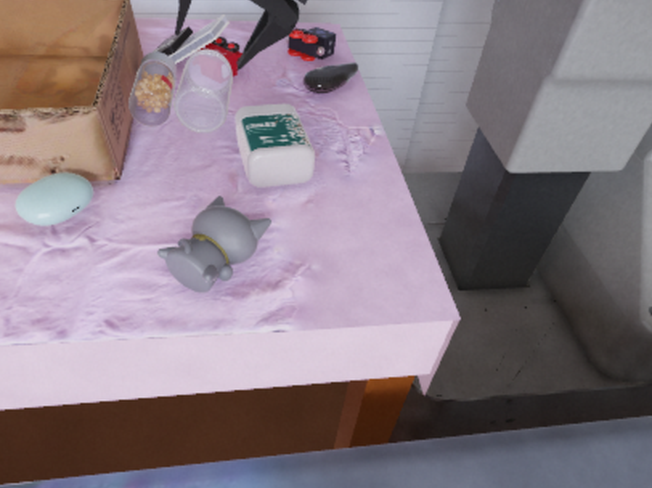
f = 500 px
Q: Edge to edge, how wide is the white green swab container at (289, 151)? Reply in plain English.
A: The white green swab container at (289, 151) is approximately 2.5 inches in width.
Q: Edge to edge, how wide is the clear plastic jar at (206, 95)? Reply in plain English.
A: The clear plastic jar at (206, 95) is approximately 2.0 inches in width.
Q: What's the z-distance of the clear bottle at (156, 82) from the camera? Reply in plain English.
A: Relative to the camera, the clear bottle at (156, 82) sits at a depth of 20.0 inches.
